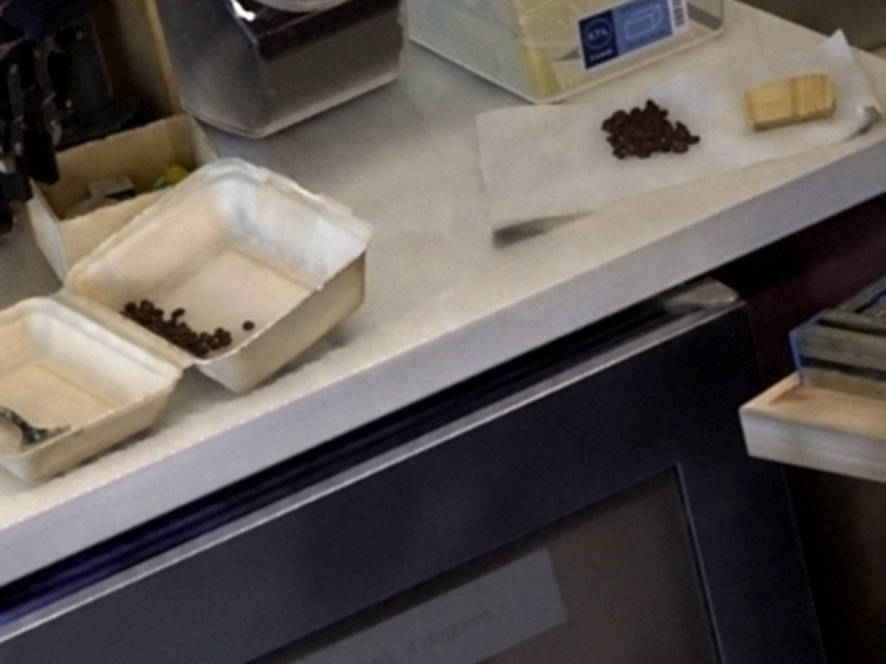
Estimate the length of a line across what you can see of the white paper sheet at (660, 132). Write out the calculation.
Real size ≈ 27.4 cm
Edges: (483, 174), (868, 84)
Apparent size = √((868 − 483)² + (174 − 84)²) = 395 px
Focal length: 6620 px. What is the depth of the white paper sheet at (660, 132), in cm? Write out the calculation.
Depth = focal length × real size / apparent size = 6620 × 27.4 / 395 = 459.2 cm
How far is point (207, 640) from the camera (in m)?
4.340
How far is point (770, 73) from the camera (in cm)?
466.9
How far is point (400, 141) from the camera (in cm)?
473.0
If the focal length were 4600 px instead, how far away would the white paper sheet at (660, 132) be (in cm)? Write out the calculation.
Depth = focal length × real size / apparent size = 4600 × 27.4 / 395 = 319.1 cm
